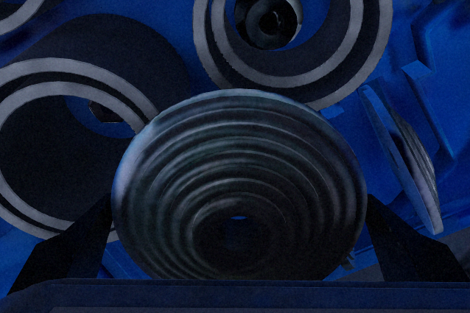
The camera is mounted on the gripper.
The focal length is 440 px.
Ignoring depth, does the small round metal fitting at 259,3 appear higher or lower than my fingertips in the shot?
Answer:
The small round metal fitting at 259,3 is higher in the shot.
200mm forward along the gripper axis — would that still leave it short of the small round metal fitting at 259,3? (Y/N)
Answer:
N
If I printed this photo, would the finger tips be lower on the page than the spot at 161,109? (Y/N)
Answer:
Y.
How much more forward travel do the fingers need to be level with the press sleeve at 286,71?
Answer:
The along-axis distance from the fingertips to the press sleeve at 286,71 works out to 6.2cm.
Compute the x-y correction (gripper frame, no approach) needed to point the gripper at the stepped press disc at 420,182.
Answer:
To center the stepped press disc at 420,182 on the tool axis, the gripper moves 8.3cm to the right and 2.0cm down.
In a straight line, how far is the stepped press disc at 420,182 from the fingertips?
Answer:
Measured from the fingertips, the stepped press disc at 420,182 is 9.1cm away.
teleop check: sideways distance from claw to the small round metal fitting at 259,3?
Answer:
The left-right offset of the small round metal fitting at 259,3 with respect to the end effector is 1.0cm to the right.
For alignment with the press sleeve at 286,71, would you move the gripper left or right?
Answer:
For alignment with the press sleeve at 286,71, the direction of travel is right.
